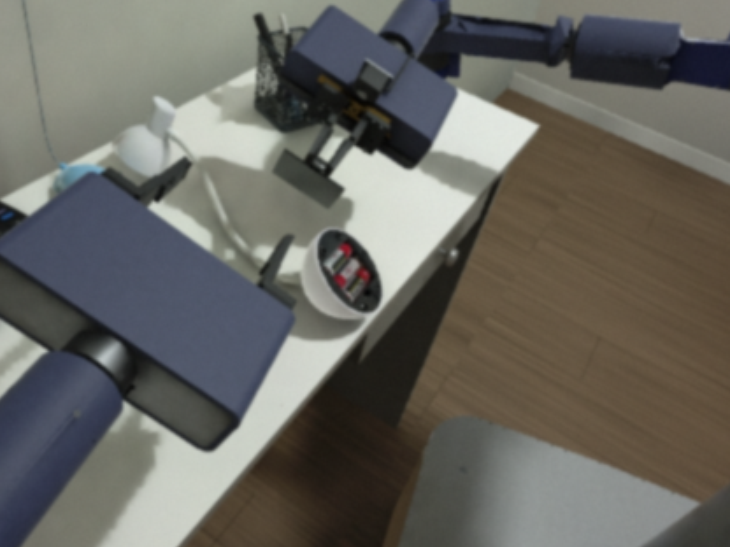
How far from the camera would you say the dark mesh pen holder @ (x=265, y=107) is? That's 807 mm.
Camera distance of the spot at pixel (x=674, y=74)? Depth: 628 mm.
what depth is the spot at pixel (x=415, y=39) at About 612 mm from the camera.
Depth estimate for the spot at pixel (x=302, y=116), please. Roughly 779 mm from the viewpoint.
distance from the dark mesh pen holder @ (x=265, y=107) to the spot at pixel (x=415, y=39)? It comes to 264 mm.
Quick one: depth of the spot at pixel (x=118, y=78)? I'd say 736 mm.
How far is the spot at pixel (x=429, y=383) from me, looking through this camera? Roughly 1487 mm.
